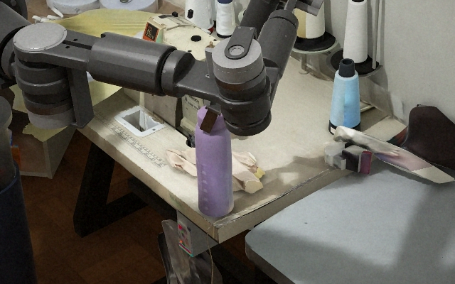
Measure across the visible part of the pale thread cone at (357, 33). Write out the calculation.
Actual span: about 4.7 cm
Endpoints: (345, 33), (367, 33)
Apparent span = 367 - 345 = 22 px
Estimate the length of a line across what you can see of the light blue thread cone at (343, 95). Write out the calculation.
Actual span: about 5.9 cm
Endpoints: (332, 96), (359, 95)
Apparent span = sqrt((359 - 332)^2 + (96 - 95)^2) = 27 px
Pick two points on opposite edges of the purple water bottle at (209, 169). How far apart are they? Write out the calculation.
Actual span: about 7.1 cm
Endpoints: (196, 170), (232, 168)
Apparent span = sqrt((232 - 196)^2 + (170 - 168)^2) = 36 px
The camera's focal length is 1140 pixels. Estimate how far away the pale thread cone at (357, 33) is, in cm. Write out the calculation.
Distance = focal length * actual span / apparent span = 1140 * 4.7 / 22 = 243.5 cm
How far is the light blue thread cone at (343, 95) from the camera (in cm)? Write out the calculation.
Distance = focal length * actual span / apparent span = 1140 * 5.9 / 27 = 249.1 cm
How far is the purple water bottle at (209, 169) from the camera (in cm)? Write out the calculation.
Distance = focal length * actual span / apparent span = 1140 * 7.1 / 36 = 224.8 cm
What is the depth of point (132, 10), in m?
2.929
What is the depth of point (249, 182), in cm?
235.4
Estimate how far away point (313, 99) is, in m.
2.635
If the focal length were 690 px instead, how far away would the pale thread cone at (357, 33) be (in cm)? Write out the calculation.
Distance = focal length * actual span / apparent span = 690 * 4.7 / 22 = 147.4 cm
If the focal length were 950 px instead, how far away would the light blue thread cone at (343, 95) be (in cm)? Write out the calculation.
Distance = focal length * actual span / apparent span = 950 * 5.9 / 27 = 207.6 cm
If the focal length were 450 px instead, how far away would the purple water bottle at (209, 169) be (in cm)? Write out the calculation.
Distance = focal length * actual span / apparent span = 450 * 7.1 / 36 = 88.8 cm
